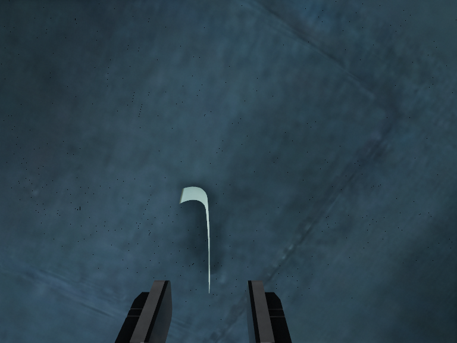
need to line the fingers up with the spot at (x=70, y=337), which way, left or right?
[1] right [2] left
2
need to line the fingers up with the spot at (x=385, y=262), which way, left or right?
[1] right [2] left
1
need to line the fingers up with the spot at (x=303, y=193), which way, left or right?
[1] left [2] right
2
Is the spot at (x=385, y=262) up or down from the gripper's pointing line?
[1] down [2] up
1
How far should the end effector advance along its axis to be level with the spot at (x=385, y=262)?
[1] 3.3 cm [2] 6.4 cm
2
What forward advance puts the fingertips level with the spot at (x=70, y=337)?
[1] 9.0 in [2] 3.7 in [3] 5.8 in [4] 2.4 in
4
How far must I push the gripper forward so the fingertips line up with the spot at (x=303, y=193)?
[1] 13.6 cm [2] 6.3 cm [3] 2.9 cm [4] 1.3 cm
2
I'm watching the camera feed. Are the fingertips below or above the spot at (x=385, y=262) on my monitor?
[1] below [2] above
1
